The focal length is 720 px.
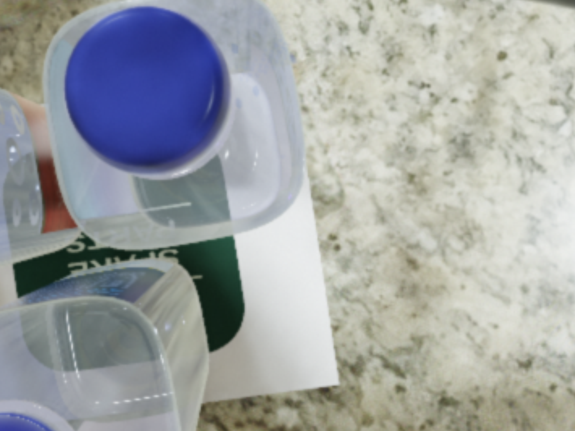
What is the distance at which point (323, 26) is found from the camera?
0.367 meters

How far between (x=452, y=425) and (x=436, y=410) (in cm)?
1.1

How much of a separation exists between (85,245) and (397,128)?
16.8 cm

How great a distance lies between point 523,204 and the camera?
14.77 inches

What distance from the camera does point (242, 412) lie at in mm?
370

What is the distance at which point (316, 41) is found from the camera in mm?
367

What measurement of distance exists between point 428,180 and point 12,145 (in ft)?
0.744

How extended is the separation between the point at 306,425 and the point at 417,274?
9.5 cm

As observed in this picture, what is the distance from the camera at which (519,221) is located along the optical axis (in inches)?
14.77

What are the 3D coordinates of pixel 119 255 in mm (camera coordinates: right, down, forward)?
(-71, 17, 299)

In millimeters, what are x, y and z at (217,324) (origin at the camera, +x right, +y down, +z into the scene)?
(-30, 46, 302)

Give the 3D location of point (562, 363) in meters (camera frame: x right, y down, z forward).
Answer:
(0.135, 0.073, 0.378)

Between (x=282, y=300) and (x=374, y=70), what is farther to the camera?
(x=374, y=70)

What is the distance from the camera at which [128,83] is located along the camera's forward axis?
0.120 meters

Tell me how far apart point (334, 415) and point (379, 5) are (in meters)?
0.209

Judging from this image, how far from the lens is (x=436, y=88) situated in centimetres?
37.1

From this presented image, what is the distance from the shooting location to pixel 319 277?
0.304m

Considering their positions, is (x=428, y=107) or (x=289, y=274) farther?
(x=428, y=107)

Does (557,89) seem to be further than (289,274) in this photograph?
Yes

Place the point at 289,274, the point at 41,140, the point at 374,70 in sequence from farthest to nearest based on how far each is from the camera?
the point at 374,70, the point at 289,274, the point at 41,140

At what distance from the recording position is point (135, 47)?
0.392 feet

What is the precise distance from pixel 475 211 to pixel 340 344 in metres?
0.095

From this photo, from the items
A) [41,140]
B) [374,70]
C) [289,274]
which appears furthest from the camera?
[374,70]
